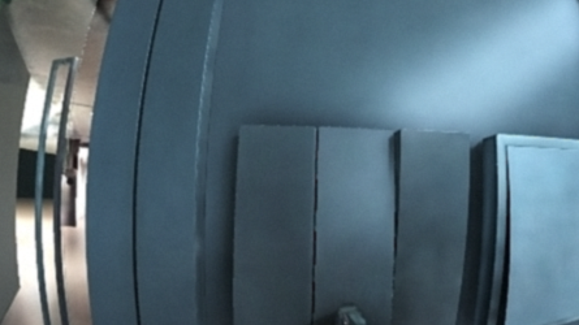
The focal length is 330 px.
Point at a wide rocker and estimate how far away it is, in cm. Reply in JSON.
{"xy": [574, 204], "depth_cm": 10.8}
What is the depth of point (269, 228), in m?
0.110
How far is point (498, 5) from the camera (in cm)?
13.2
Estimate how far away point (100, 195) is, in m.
0.111
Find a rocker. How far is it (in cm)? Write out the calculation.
Pixel: (262, 287)
Endpoints: (234, 241), (313, 243)
Size in the image = sqrt((313 - 234)**2 + (243 - 241)**2) = 79 px
Real size ~ 2.7 cm
Distance from the camera = focal length * real size / size in the image = 330 * 2.7 / 79 = 11.3 cm
